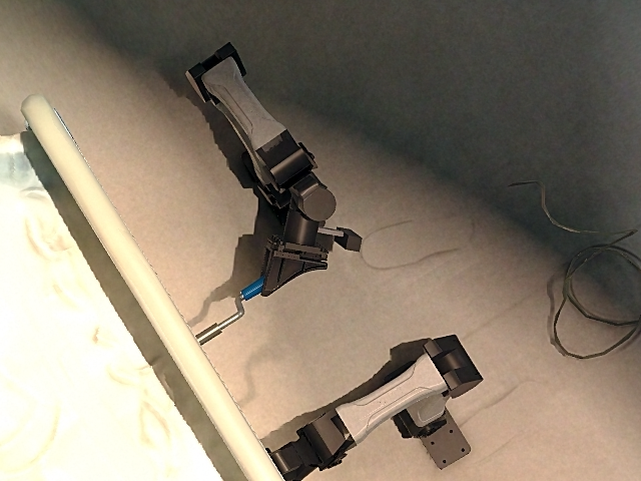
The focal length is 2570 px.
**How far would I have to move to get from the bed crank near (209, 333) to the spot at (369, 181) in a straight line, in meters?**
0.62

**Estimate the distance between the camera and the hospital bed near (133, 261). (in meters)**
3.94

**The spot at (368, 416) is how far from the hospital bed near (133, 261), in meters?**
0.54

**What depth would a depth sensor at the camera report for the spot at (267, 299), in meters?**
4.77

**Tell me how far into the scene the bed crank near (209, 333) sits, measured from the camera. (in meters)**
4.32

**Estimate how far from the lens the spot at (284, 122) is. (in meters)**
4.84

**Depth to the spot at (103, 179), please. (in meters)**
4.83

**Camera-to-spot at (557, 425) range, in meters?**
4.69

